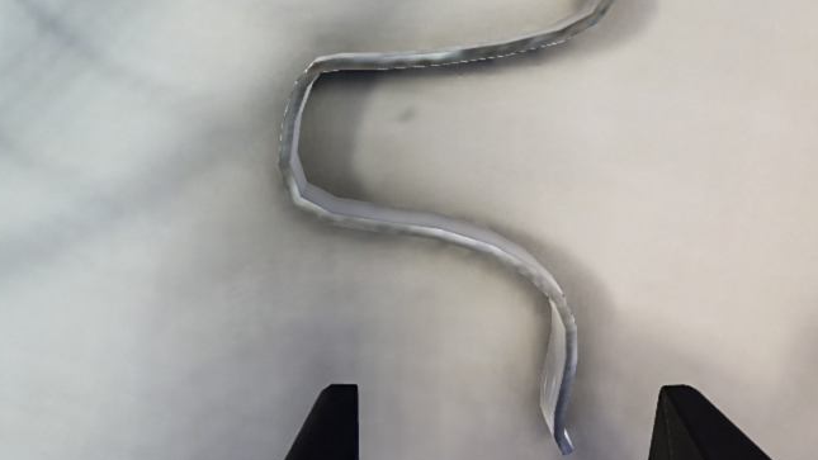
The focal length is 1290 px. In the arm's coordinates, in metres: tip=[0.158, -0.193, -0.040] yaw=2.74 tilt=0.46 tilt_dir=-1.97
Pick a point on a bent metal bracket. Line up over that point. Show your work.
Bent metal bracket: at (557, 387)
Where the gripper would land: (465, 297)
Gap right in the picture ≈ 0.012 m
Gap up in the picture ≈ -0.009 m
Picture right, in the arm's axes = (cos(yaw), sin(yaw)) = (cos(2.74), sin(2.74)) = (-0.920, 0.391)
Picture up, in the arm's axes = (-sin(yaw), cos(yaw)) = (-0.391, -0.920)
Move = gap right × picture right + gap up × picture up = 0.012 × (-0.920, 0.391) + (-0.009) × (-0.391, -0.920) = (-0.008, 0.013) m
Target = tip + move = (0.158, -0.193) + (-0.008, 0.013) = (0.150, -0.180) m
Distance to move = √((-0.008)² + 0.013²) = 0.015 m
Lined up to begin with (within 0.02 m)? 0.015 < 0.02, so yes
